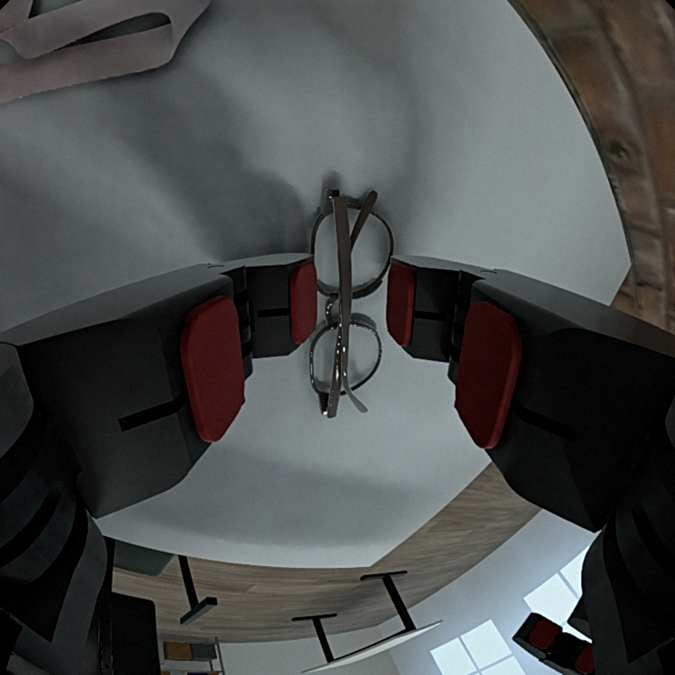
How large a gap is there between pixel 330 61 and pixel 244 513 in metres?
0.355

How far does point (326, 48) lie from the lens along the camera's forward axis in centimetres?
12.3

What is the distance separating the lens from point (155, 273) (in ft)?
0.505

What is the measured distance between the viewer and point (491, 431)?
0.066 m

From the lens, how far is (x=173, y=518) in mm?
246

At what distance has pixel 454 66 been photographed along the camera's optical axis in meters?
0.143

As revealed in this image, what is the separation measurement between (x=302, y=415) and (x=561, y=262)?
26.8 cm

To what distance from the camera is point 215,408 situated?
74mm

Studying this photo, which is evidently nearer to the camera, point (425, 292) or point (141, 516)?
point (425, 292)

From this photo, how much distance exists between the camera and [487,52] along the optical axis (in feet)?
0.463

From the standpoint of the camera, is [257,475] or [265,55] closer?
[265,55]

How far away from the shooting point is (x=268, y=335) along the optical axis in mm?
128

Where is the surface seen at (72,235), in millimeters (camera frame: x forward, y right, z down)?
(127, -142, -54)

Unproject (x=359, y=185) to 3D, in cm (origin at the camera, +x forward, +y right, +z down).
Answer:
(16.7, 1.2, -8.5)

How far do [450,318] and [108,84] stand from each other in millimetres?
199

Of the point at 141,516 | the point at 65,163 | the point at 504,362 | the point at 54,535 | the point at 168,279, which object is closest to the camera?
the point at 54,535

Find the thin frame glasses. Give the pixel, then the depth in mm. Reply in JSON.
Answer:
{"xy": [337, 360], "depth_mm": 183}

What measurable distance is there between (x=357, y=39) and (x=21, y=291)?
0.239m
